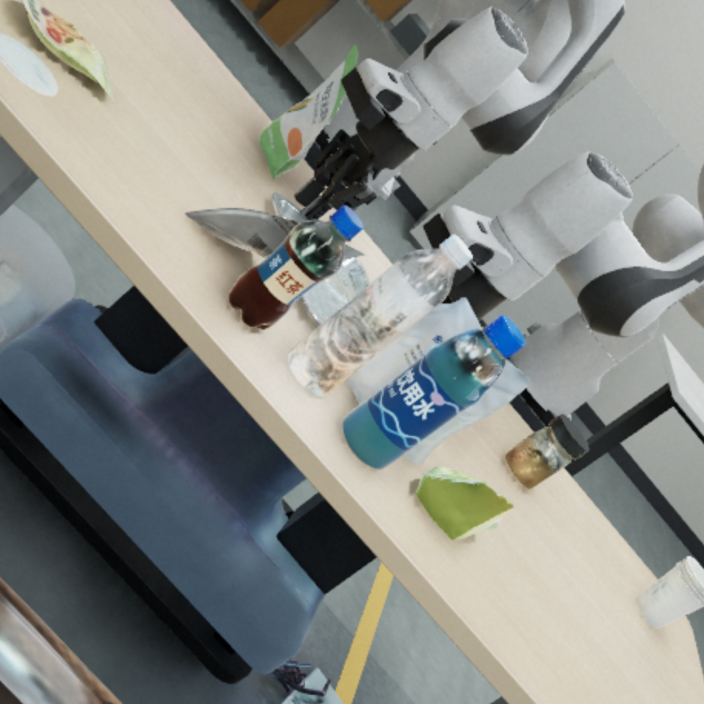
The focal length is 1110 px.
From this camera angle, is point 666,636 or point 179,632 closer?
point 666,636

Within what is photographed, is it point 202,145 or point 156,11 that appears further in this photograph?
point 156,11

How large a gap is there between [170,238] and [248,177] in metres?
0.333

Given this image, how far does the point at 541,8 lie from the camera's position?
5.560ft

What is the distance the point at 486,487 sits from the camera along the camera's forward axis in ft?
3.796

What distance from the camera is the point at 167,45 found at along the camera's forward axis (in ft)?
4.969

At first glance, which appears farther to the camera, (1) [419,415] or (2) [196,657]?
(2) [196,657]

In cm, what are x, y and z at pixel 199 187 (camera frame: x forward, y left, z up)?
(127.6, 17.3, 18.7)

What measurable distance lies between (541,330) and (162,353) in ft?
2.172

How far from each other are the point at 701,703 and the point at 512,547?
1.492 ft

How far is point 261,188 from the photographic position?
1.446 meters

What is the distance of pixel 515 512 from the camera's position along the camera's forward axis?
1430 mm

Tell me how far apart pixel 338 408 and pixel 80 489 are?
85.5 cm

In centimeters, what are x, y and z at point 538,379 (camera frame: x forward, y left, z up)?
(182.6, -30.9, -4.6)

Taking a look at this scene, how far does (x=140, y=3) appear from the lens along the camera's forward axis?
1540 mm

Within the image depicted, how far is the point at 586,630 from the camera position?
1356 mm

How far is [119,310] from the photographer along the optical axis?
1.966 meters
